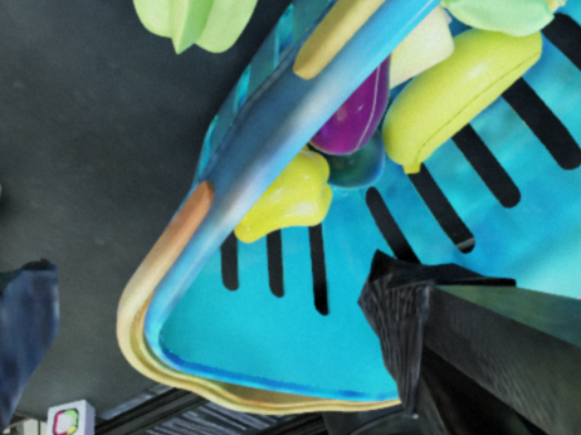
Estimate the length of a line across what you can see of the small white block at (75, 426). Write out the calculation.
Real size ≈ 4.3 cm
Endpoints: (46, 425), (94, 427)
Size in pixels = √((94 - 46)² + (427 - 425)²) = 48 px
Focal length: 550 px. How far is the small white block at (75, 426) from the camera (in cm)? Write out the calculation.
Distance = focal length · real size / size in pixels = 550 · 4.3 / 48 = 49.3 cm
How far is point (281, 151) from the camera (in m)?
0.150
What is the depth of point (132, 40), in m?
0.254
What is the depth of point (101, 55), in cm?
25.8
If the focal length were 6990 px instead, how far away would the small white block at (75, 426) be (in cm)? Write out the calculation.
Distance = focal length · real size / size in pixels = 6990 · 4.3 / 48 = 626.2 cm
